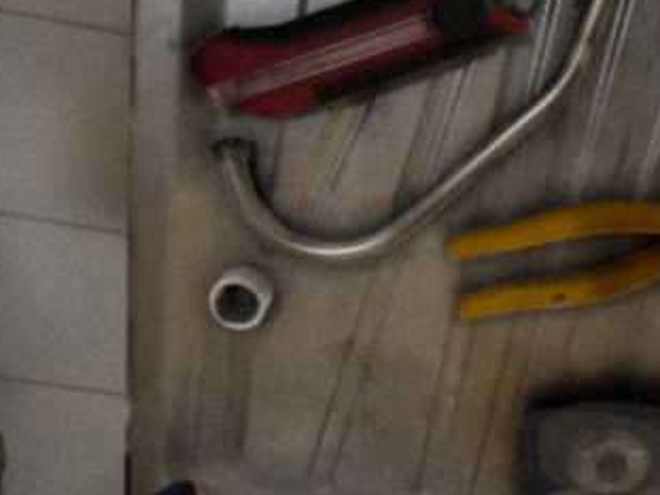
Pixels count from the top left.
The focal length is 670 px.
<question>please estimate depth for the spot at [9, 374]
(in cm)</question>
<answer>148.2 cm</answer>
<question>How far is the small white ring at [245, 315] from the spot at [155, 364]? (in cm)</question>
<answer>6.4 cm</answer>
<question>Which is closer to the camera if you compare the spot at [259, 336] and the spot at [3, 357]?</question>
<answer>the spot at [259, 336]</answer>
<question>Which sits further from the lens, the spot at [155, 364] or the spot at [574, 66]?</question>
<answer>the spot at [155, 364]</answer>
